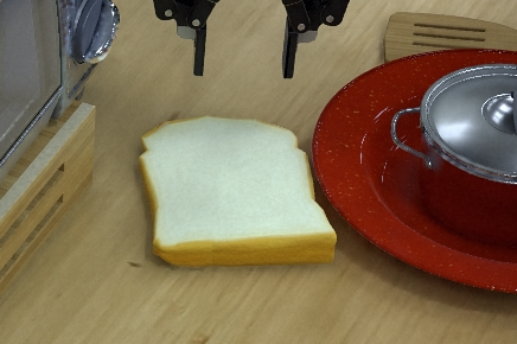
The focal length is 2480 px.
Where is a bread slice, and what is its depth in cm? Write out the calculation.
Position in the image: (210, 185)
Endpoints: (145, 193), (314, 188)
Size in pixels = √((314 - 145)² + (193 - 188)²) = 169 px
Actual size ≈ 10.7 cm
Distance = focal length × actual size / size in pixels = 2480 × 10.7 / 169 = 157.0 cm
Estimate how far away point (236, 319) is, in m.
1.507
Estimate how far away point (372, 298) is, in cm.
152.9
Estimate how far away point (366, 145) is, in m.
1.617
